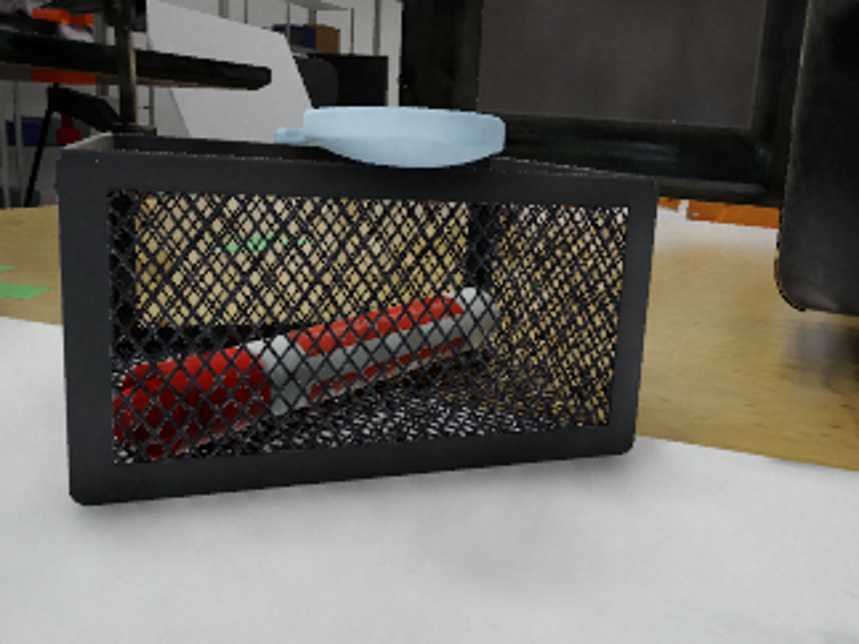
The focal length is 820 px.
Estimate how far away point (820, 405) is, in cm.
22.9
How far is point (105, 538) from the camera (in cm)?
13.0
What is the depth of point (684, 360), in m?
0.267
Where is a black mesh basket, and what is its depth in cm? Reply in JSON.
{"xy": [107, 182], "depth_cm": 13.1}
